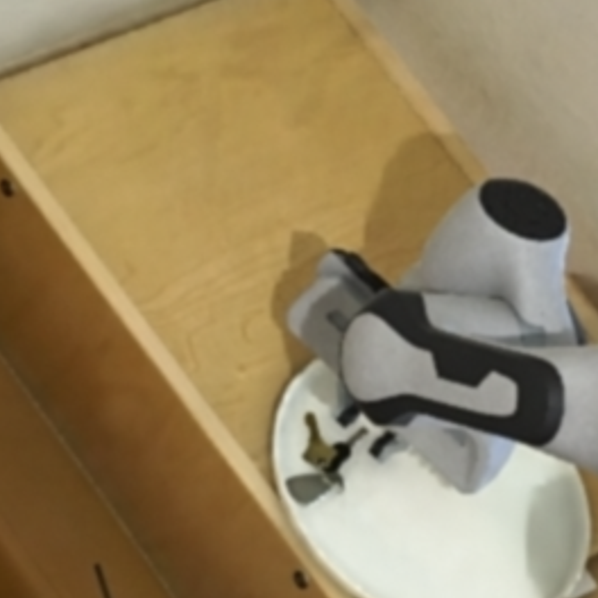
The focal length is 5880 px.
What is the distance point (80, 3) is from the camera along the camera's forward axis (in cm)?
460.7

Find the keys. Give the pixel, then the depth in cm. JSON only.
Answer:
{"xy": [327, 460], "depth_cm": 446.6}

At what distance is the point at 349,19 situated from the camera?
15.677 feet

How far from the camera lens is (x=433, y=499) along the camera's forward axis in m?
4.500

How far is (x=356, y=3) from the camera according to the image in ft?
15.723

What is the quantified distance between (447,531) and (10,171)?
0.436 metres

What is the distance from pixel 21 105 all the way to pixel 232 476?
353 mm

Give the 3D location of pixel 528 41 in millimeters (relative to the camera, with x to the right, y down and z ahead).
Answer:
(188, -210, 4800)

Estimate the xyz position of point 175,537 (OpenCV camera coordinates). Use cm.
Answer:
(-9.5, 18.4, 451.7)

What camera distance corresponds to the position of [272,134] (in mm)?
4667

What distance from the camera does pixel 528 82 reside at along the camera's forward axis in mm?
4815

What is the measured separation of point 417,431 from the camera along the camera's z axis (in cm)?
443.2

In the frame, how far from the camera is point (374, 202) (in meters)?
4.669
